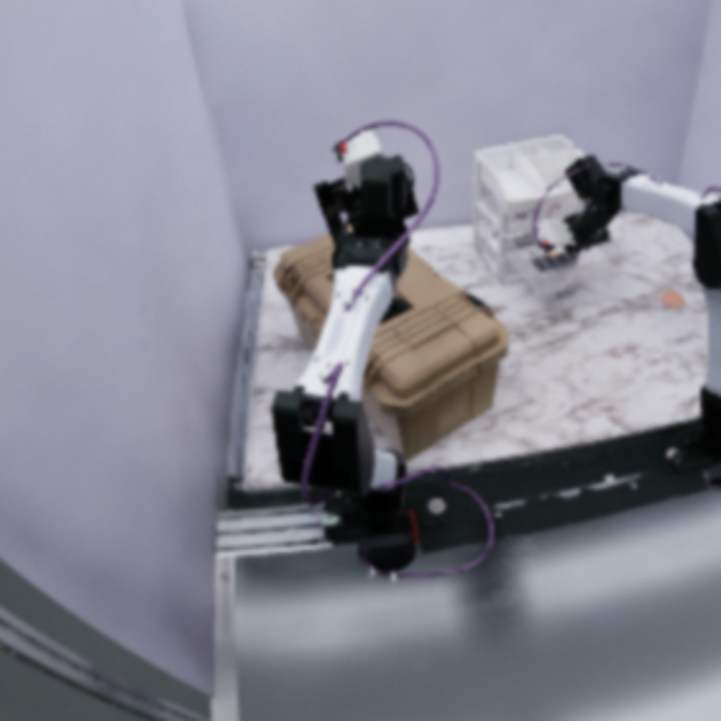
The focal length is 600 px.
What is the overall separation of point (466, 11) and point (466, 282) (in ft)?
2.02

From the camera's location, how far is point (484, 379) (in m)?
1.01

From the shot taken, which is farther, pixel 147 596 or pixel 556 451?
pixel 556 451

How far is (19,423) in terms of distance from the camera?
1.650ft

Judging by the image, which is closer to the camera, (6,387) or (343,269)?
(6,387)

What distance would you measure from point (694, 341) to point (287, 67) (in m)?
1.07

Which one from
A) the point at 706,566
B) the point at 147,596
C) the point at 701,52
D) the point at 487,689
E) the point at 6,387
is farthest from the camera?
the point at 701,52

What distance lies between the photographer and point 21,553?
1.526ft

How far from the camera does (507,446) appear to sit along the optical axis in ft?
3.40

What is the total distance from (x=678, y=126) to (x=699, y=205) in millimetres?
748

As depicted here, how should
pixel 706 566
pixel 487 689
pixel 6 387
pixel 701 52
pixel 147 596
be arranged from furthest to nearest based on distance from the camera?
pixel 701 52 > pixel 706 566 > pixel 487 689 > pixel 147 596 > pixel 6 387

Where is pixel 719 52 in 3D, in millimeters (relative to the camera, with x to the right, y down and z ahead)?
(829, -719, 1084)

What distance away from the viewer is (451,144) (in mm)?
1339

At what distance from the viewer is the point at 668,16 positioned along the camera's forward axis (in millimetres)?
1088

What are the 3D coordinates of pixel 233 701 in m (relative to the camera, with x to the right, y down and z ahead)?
(-0.205, 0.503, 0.782)

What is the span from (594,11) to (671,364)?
0.81m

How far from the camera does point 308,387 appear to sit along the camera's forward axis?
60.9 centimetres

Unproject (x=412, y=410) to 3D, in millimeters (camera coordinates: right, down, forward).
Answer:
(79, 76, 908)

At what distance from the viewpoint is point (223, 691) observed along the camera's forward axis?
794 mm

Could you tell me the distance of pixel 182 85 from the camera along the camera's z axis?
3.546 ft

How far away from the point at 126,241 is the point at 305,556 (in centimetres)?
55.0

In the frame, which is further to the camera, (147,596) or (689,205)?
(689,205)

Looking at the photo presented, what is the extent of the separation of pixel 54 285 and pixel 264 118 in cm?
82.3
